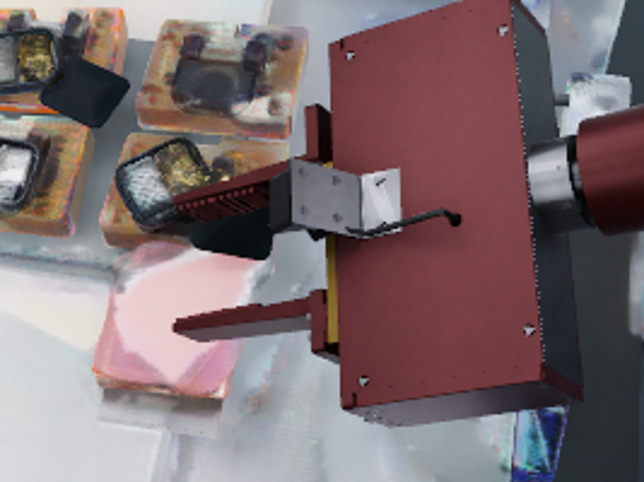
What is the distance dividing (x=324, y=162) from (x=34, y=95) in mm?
232

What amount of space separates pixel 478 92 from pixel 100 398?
0.26 meters

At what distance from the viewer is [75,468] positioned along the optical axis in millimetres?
629

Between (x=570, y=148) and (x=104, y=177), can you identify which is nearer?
(x=570, y=148)

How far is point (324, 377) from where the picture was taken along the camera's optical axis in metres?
0.68

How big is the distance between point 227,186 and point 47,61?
7.03 inches

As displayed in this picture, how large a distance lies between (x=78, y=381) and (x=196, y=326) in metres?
0.12

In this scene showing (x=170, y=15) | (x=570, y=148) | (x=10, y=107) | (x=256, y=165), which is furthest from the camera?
(x=170, y=15)

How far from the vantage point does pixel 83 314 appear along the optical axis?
2.211ft

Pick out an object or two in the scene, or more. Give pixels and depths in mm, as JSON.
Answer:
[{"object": "orange jig", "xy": [218, 71], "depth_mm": 710}]

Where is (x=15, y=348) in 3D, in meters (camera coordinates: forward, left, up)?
(0.664, 0.158, -0.055)

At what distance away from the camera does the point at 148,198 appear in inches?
25.38

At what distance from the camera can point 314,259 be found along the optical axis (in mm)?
718

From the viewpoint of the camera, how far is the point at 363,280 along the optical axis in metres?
0.51

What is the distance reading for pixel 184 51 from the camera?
0.71 m

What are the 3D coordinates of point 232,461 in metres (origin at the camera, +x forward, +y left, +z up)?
(0.656, 0.045, -0.112)

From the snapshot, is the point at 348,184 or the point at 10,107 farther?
the point at 10,107

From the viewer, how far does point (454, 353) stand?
0.48m
